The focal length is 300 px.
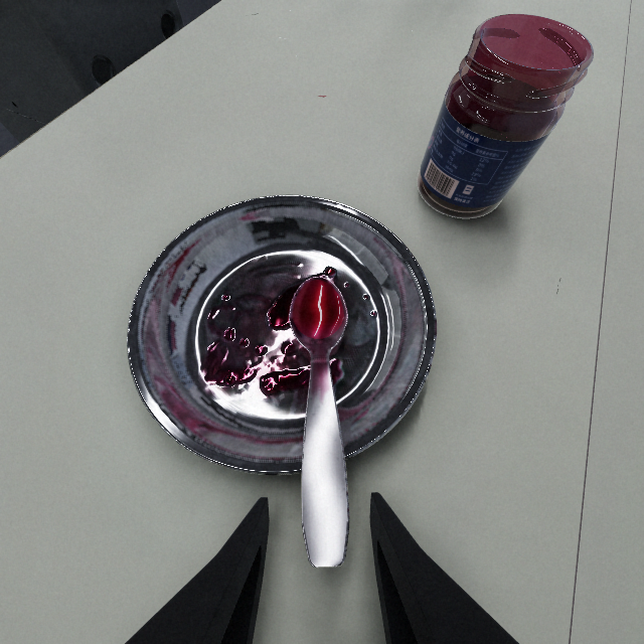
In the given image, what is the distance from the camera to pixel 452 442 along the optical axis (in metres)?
0.14

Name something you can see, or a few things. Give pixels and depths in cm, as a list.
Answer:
- spoon (322,300): 16.4 cm
- open jam jar (478,110): 14.3 cm

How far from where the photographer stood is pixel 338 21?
0.31 meters

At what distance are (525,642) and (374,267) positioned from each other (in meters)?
0.17

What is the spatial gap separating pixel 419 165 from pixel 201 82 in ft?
0.67

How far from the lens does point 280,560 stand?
0.396 feet

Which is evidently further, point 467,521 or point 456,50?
point 456,50

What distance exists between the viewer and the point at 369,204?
0.20 meters

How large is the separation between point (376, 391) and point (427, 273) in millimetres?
82

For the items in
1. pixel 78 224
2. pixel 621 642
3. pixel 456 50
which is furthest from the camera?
pixel 456 50

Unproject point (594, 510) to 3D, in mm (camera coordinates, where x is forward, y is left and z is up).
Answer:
(130, -118, -82)

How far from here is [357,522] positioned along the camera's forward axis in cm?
12.6

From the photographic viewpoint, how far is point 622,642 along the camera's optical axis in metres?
0.11

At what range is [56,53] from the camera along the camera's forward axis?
0.31 m

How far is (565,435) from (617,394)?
38 millimetres

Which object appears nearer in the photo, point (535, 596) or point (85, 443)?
point (535, 596)

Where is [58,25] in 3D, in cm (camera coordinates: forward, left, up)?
(29.5, 25.9, 29.2)

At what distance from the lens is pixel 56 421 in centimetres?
14.2
